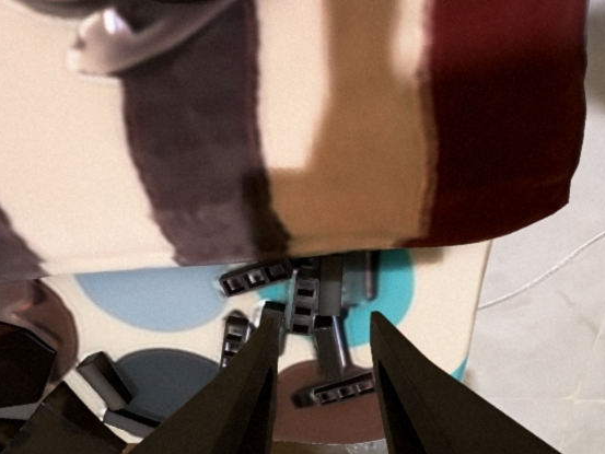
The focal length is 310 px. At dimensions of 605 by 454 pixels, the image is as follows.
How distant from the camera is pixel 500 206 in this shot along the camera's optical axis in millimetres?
136

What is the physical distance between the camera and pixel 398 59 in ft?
0.375

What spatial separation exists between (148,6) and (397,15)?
0.101m

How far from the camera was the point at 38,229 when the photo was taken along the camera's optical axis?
0.577 feet

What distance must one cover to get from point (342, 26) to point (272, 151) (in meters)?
0.057

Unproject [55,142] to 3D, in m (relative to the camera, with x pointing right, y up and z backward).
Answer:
(-0.113, 0.039, -0.152)

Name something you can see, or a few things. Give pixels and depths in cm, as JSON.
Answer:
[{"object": "black rectangular block", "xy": [328, 263], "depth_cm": 17.8}]

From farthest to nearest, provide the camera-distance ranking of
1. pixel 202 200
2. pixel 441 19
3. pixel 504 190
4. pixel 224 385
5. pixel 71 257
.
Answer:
pixel 71 257 > pixel 202 200 > pixel 504 190 > pixel 441 19 > pixel 224 385

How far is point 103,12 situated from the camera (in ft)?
0.438

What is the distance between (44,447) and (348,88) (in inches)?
12.32

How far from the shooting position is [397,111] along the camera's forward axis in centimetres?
11.9

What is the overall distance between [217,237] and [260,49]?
0.092 meters

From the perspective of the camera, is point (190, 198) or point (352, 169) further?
point (190, 198)

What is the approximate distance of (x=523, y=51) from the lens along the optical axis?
0.366ft

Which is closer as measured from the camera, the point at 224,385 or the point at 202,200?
the point at 224,385

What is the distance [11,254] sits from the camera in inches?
7.25

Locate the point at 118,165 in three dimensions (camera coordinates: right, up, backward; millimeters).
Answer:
(-86, 30, -154)

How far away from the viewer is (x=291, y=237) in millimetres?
160
